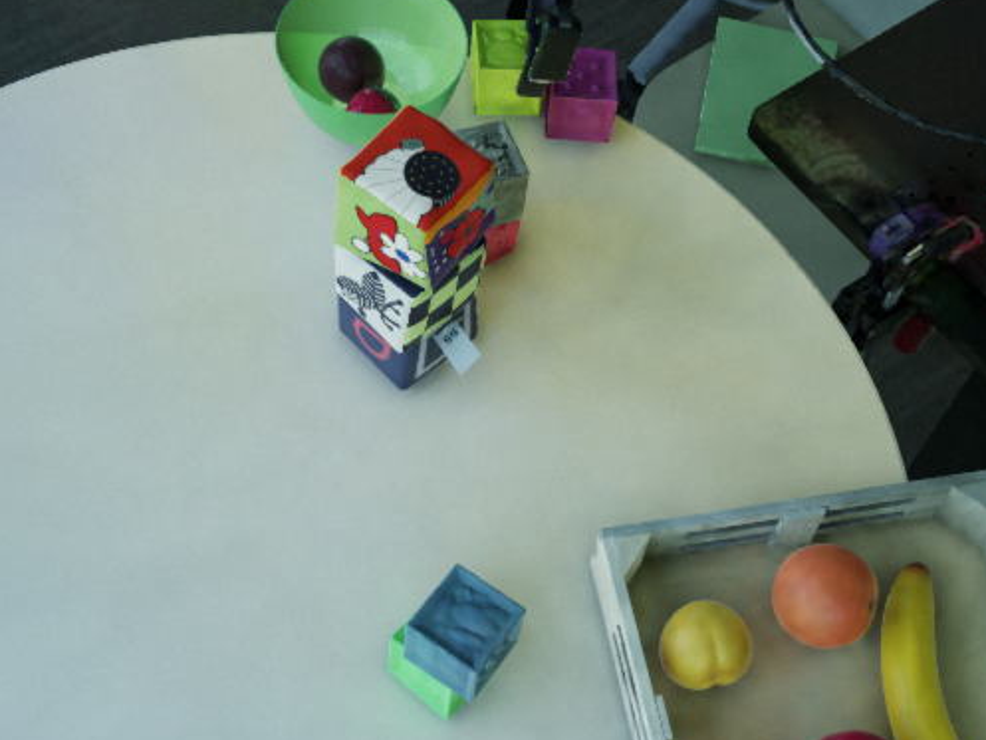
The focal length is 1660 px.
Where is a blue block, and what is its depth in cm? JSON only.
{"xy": [467, 621], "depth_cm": 104.1}
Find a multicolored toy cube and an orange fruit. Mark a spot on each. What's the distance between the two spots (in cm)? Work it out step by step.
Multicolored toy cube: at (379, 215), depth ≈ 104.9 cm
Orange fruit: at (816, 600), depth ≈ 112.3 cm
Offset across the image ≈ 38.1 cm
Depth offset = 112.3 − 104.9 = 7.4 cm
Total distance = √(offset across the image² + depth offset²) = √(38.1² + 7.4²) = 38.8 cm
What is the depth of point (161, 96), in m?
1.359
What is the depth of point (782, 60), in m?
2.304
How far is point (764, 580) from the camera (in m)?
1.197
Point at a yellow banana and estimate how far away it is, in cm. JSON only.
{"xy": [921, 691], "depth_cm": 112.3}
